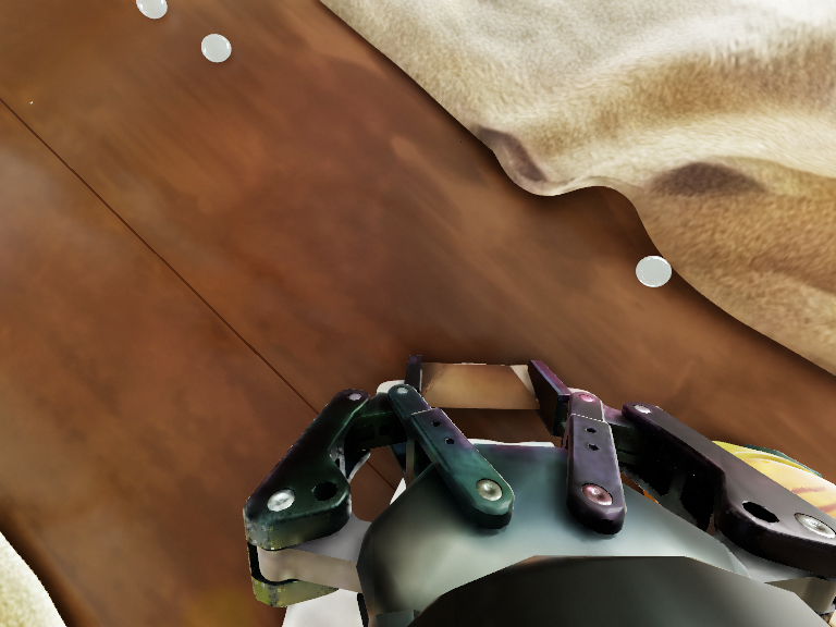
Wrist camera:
(1) How far from the tips of my gripper is the glass bead at x=651, y=271?
A: 0.118m
B: 0.029m
C: 0.014m
D: 0.058m
Solution: A
